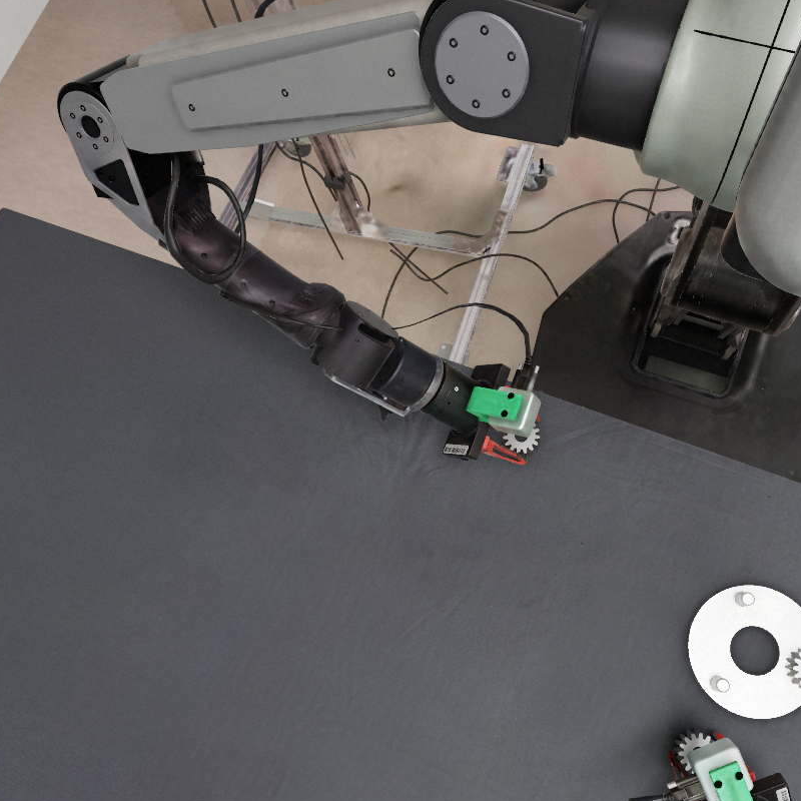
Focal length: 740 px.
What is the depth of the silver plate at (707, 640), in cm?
78.0
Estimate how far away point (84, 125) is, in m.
0.604
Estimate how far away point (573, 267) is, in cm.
189.3
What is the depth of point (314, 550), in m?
0.872
